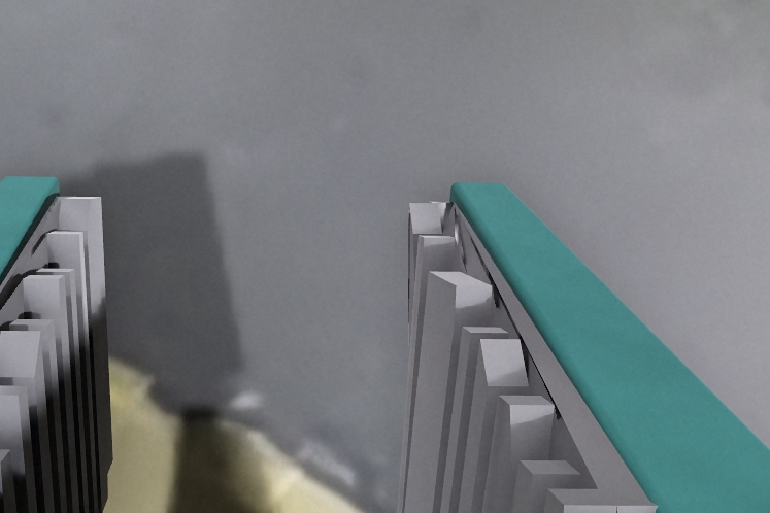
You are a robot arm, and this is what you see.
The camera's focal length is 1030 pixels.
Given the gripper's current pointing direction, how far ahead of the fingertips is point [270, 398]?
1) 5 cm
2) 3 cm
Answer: 2)
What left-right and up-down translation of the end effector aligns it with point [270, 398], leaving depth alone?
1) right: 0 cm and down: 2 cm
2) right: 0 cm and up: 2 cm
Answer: 1)
